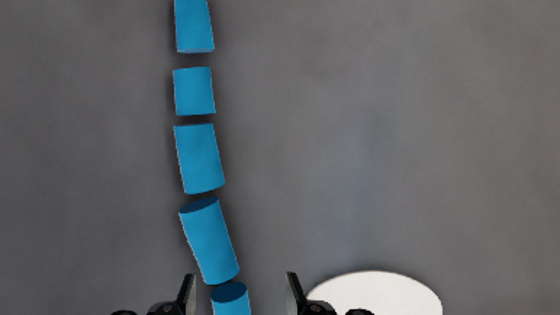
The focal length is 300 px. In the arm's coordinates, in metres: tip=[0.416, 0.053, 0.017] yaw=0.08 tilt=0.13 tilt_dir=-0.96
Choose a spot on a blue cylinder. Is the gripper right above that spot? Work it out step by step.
Blue cylinder: pixel (221, 296)
Going straight down, the gripper lands at: (235, 245)
Offset right in the image ≈ -0.012 m
Offset up in the image ≈ -0.032 m
Image right, in the arm's axes = (cos(yaw), sin(yaw)) = (cos(0.08), sin(0.08)) = (0.997, 0.080)
Image up, in the arm's axes = (-sin(yaw), cos(yaw)) = (-0.080, 0.997)
Move = offset right * image right + offset up * image up = -0.012 * (0.997, 0.080) + (-0.032) * (-0.080, 0.997) = (-0.009, -0.033) m
Target = tip + move = (0.416, 0.053) + (-0.009, -0.033) = (0.407, 0.020) m
Length of the move = sqrt((-0.009)^2 + (-0.033)^2) = 0.034 m
Lined up (within 0.02 m)? 0.034 >= 0.02, so no
